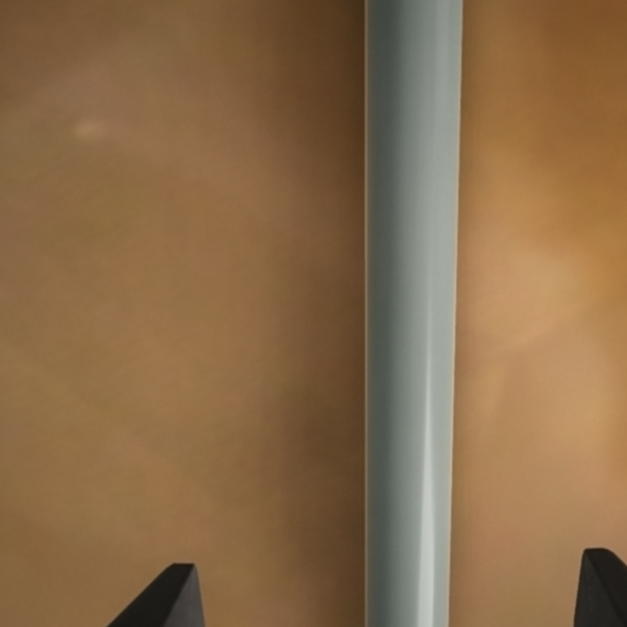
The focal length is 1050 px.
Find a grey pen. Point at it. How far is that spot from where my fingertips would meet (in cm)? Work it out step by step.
Where the fingertips would meet: at (388, 597), depth ≈ 12.5 cm
Grey pen: at (423, 280), depth ≈ 14.9 cm
Ahead = object depth − fingertip depth = 14.9 − 12.5 = 2.4 cm
Right of the fingertips ≈ 0.5 cm
Down from the fingertips ≈ -4.0 cm
Total distance = √(ahead² + right² + down²) = √(2.4² + 0.5² + (-4.0)²) = 4.7 cm
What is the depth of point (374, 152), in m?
0.147
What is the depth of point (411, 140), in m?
0.144
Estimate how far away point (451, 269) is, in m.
0.152
